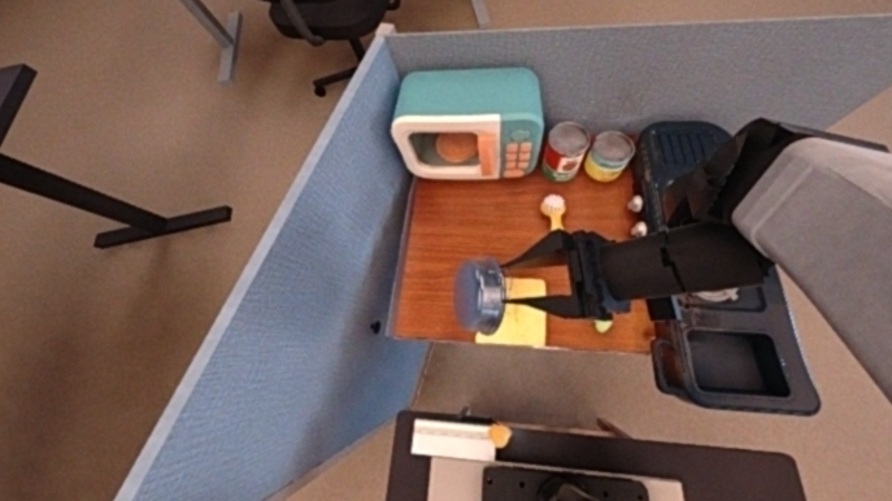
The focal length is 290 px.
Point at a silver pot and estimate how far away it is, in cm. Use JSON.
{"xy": [471, 282], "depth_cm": 33.5}
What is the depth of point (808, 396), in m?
0.35
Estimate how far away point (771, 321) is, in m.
0.39
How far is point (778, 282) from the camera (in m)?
0.40
